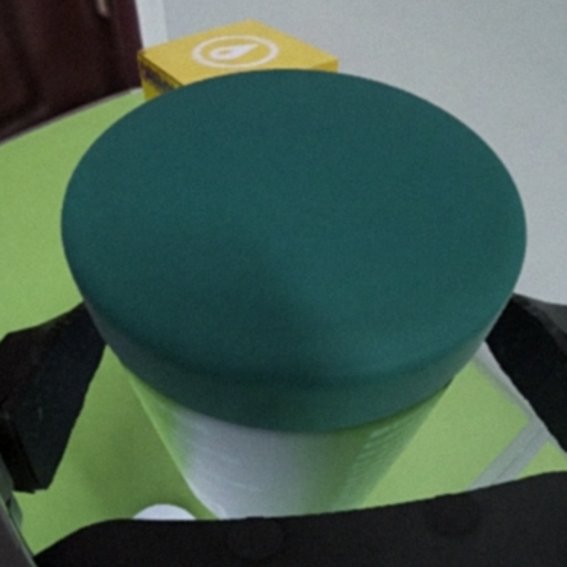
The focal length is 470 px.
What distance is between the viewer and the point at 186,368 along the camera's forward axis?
0.228 feet

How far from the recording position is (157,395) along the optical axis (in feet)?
0.302

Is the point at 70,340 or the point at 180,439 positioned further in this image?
the point at 180,439

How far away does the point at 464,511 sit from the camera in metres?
0.043

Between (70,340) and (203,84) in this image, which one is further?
(203,84)

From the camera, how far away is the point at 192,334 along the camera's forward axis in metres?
0.071

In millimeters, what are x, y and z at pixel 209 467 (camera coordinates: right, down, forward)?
(-19, 49, 117)

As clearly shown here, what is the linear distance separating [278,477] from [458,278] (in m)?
0.065

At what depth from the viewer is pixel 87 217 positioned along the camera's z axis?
3.45 inches

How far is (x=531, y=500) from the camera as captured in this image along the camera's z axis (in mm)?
43

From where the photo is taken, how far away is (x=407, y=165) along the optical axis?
0.100 metres

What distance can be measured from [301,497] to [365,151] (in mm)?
95

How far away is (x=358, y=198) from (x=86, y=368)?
0.070 meters

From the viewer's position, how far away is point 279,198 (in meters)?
0.091

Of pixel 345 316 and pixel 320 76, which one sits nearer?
pixel 345 316

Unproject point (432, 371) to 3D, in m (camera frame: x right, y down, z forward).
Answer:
(0.025, 0.015, 0.074)

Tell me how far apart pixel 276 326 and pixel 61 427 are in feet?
0.157

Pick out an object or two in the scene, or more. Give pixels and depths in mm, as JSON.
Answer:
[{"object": "green canister", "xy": [240, 223], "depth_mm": 87}]
